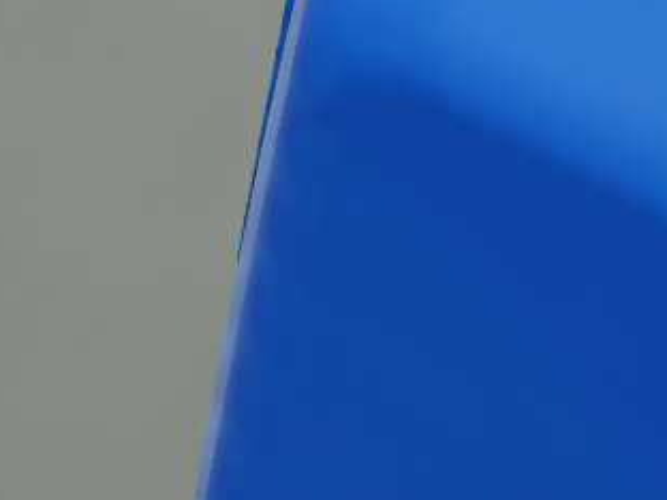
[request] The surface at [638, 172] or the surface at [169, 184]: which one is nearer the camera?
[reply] The surface at [638, 172].
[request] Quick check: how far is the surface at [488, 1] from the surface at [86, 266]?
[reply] 1.818 meters.
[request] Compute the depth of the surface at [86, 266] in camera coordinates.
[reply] 2.160 meters.
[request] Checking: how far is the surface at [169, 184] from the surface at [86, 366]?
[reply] 0.120 meters.
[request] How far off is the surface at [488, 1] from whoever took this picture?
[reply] 0.346 meters.
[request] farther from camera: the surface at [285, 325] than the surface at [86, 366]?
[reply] No.
